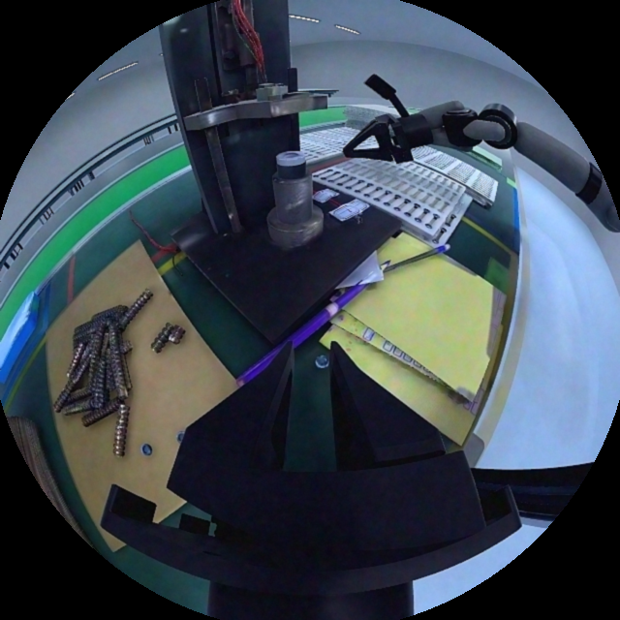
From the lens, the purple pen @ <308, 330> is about 17.0 centimetres away.
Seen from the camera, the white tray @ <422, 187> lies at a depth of 29.7 centimetres.
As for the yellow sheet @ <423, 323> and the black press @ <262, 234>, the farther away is the black press.
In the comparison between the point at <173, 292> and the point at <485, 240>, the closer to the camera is the point at <173, 292>.
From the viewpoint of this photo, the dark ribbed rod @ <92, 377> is 13.5 centimetres away.
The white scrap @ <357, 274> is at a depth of 20.0 centimetres.
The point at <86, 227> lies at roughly 33.6 centimetres from the camera.
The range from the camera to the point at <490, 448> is 68.1 centimetres.
